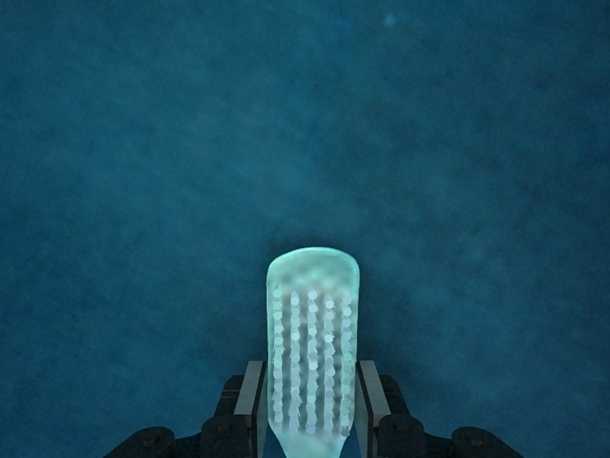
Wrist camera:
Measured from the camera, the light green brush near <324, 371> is 6 inches away.
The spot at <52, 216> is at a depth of 8 inches.
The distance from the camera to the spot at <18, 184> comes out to 7 inches.
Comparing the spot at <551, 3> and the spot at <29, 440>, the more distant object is the spot at <29, 440>.
